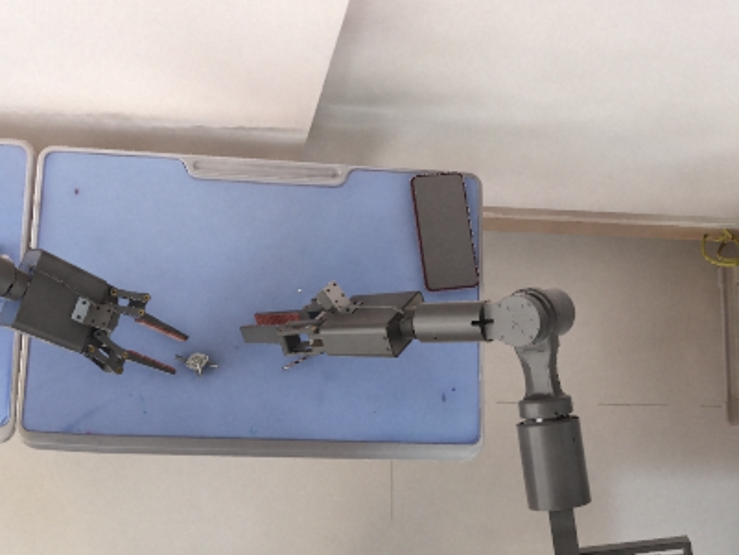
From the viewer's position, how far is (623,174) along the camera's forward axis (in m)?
1.97

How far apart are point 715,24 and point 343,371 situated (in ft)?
2.12

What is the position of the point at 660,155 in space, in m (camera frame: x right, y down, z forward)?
(0.493, -0.206, 1.871)

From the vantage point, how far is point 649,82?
1558mm

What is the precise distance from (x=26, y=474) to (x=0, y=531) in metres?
0.11

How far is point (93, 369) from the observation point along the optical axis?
4.631 feet

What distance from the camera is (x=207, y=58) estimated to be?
132.4 cm

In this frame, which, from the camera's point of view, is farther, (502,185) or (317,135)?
(502,185)

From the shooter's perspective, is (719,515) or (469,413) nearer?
(469,413)

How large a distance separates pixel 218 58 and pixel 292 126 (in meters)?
0.23

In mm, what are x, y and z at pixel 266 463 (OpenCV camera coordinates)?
(-201, 362, 2151)

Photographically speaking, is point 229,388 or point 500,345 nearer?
point 229,388

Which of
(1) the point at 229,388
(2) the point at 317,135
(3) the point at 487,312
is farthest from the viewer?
(2) the point at 317,135

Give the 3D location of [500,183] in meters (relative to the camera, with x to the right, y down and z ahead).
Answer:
(0.240, -0.172, 2.025)

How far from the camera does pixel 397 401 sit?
1.47 meters

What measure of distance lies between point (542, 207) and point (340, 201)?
0.77m

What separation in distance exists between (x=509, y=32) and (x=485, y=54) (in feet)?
0.24

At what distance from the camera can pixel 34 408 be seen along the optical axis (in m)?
1.39

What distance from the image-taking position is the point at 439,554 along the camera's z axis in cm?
216.6

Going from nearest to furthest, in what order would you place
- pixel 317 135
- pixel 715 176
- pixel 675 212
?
pixel 317 135 → pixel 715 176 → pixel 675 212

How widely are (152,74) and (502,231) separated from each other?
1.11m

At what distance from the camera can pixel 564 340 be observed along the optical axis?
2302 mm

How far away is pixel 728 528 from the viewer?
2.27m
